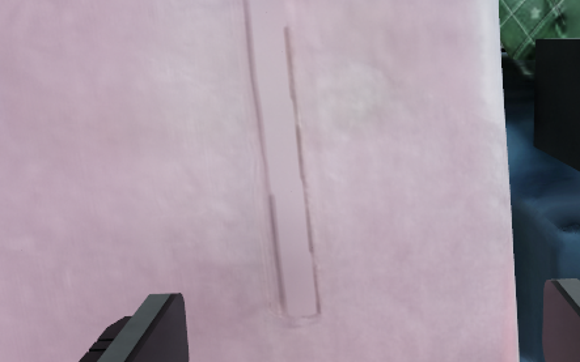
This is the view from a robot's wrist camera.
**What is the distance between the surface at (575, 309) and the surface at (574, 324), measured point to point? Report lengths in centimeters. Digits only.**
0.3

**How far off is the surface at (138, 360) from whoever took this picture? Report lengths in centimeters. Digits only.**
11.9

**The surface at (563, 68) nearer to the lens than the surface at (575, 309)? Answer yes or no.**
No

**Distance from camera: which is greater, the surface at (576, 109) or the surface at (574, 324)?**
surface at (576, 109)

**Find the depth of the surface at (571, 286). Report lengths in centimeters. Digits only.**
13.0

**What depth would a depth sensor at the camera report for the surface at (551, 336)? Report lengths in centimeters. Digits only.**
13.6

